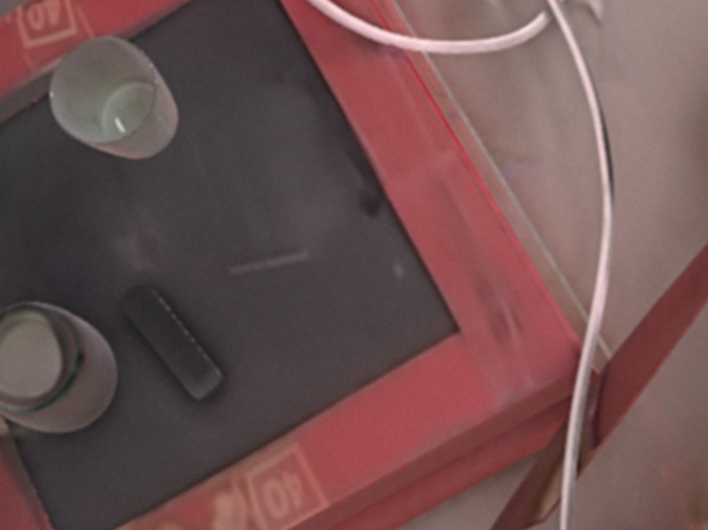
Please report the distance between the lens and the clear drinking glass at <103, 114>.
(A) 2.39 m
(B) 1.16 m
(A) 2.39 m
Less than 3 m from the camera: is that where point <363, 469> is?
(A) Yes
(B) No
(A) Yes
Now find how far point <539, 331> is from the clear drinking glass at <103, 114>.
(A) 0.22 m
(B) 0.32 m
(B) 0.32 m
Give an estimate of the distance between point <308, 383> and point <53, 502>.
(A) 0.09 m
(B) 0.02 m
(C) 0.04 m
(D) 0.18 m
(D) 0.18 m
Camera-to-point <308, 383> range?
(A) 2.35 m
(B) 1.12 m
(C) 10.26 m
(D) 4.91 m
(A) 2.35 m
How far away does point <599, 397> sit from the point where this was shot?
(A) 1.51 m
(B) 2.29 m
(B) 2.29 m
